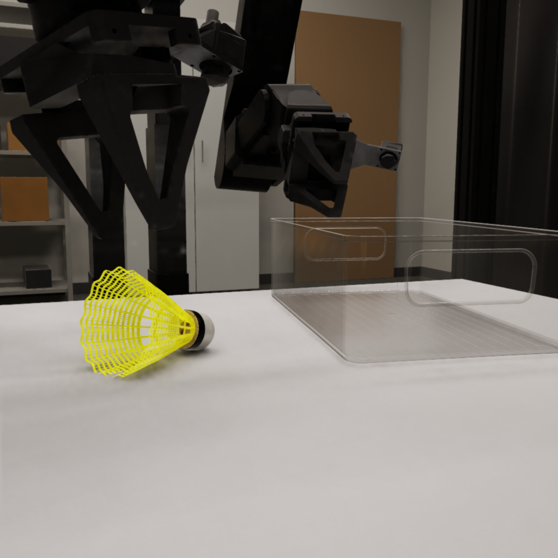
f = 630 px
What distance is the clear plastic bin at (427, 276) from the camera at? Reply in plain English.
The distance between the lens and the clear plastic bin at (427, 276) is 61.0 centimetres.
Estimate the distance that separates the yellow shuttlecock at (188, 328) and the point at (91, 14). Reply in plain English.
Taking depth into account, the yellow shuttlecock at (188, 328) and the point at (91, 14) are 18.1 centimetres apart.
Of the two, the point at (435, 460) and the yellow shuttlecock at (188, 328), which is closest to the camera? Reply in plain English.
Between the point at (435, 460) and the yellow shuttlecock at (188, 328), the one more in the foreground is the point at (435, 460).
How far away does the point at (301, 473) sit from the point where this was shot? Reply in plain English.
The point at (301, 473) appears at a camera distance of 22.9 centimetres.
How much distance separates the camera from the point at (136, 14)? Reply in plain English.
The distance between the camera and the point at (136, 14) comes out to 29.2 centimetres.
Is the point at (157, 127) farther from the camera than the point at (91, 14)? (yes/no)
yes
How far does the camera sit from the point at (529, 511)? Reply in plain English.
The estimated depth of the point at (529, 511) from the camera is 20.2 centimetres.
